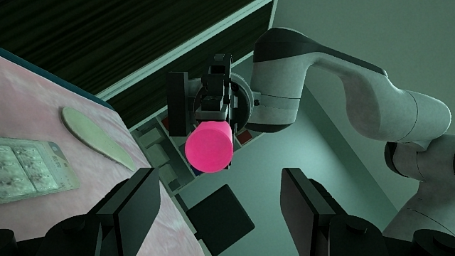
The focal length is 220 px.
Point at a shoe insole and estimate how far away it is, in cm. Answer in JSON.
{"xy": [92, 136], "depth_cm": 55.7}
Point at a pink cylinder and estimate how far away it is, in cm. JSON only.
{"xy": [206, 145], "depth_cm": 18.3}
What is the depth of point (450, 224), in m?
0.429
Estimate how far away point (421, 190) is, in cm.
48.6
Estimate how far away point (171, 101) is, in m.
0.309
